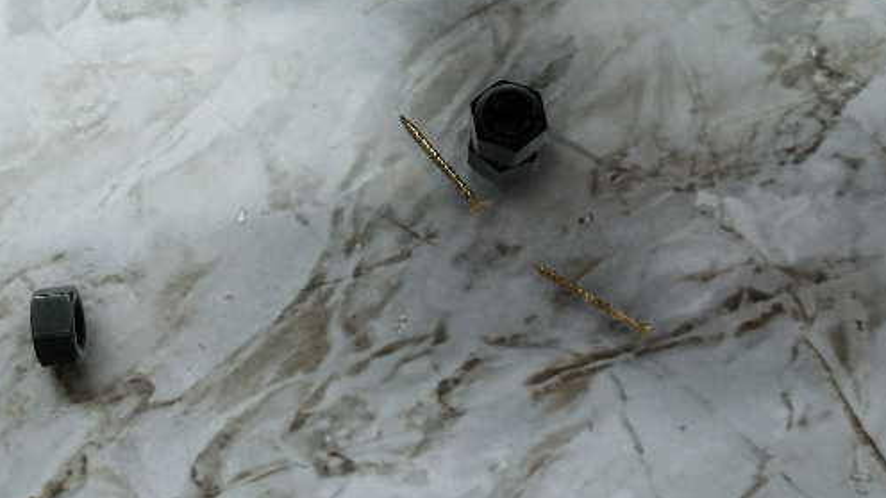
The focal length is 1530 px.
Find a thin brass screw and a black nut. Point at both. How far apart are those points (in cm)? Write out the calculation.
Thin brass screw: at (633, 323), depth ≈ 44.1 cm
Black nut: at (526, 102), depth ≈ 44.7 cm
Gap in the image plane ≈ 7.1 cm
Depth gap = 44.7 - 44.1 = 0.6 cm
Straight-line distance = sqrt(gap in the image plane^2 + depth gap^2) = sqrt(7.1^2 + 0.6^2) = 7.1 cm
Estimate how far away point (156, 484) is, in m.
0.43
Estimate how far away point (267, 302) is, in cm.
45.1
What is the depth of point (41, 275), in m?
0.46
